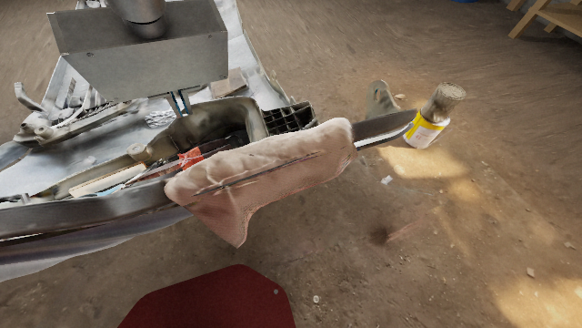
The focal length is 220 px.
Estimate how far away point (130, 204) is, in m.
0.12
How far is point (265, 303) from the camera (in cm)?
62.7
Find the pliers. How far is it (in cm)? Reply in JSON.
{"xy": [195, 158], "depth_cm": 41.5}
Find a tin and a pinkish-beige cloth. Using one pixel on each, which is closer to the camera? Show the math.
Tin: pixel (442, 96), depth ~ 110.7 cm
Pinkish-beige cloth: pixel (332, 142), depth ~ 13.6 cm
Depths: 13.6 < 110.7
Closer: pinkish-beige cloth
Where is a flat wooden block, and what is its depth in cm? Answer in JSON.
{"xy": [103, 183], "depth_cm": 41.0}
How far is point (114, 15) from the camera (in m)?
0.20
